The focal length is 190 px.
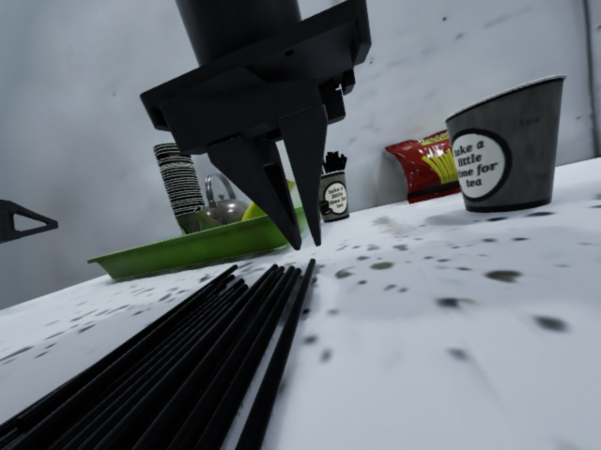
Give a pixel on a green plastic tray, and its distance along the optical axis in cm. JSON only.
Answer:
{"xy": [115, 264], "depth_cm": 30.0}

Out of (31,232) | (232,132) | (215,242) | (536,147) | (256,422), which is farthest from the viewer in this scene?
(31,232)

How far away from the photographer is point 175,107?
83 mm

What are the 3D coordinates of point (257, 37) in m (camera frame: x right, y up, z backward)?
(-0.017, 0.075, -0.077)

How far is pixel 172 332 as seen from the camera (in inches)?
3.35

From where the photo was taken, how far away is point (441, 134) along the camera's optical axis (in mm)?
371

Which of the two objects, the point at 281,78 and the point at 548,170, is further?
the point at 548,170

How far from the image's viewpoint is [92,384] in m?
0.056

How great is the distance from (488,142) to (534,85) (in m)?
0.038

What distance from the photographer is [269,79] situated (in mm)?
92

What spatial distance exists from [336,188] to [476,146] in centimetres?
20.7

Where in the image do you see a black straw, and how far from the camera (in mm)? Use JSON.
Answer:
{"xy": [268, 398], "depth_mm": 44}

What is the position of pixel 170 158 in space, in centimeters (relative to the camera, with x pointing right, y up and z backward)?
(-28.6, 14.5, -41.9)

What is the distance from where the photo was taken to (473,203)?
17.1 centimetres

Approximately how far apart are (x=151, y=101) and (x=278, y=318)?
10.9 centimetres

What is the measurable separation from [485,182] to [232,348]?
8.36 inches

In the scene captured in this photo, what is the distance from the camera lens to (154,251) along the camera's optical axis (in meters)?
0.272

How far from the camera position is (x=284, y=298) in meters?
0.090

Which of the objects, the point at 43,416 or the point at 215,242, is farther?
the point at 215,242
